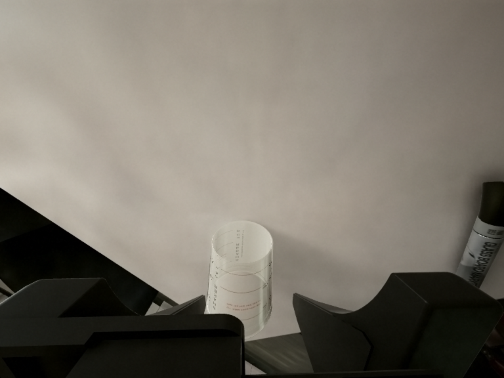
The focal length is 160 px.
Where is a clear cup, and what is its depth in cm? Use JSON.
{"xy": [247, 254], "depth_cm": 16.4}
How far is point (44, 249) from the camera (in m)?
0.529
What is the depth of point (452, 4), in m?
0.093
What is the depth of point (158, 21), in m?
0.134
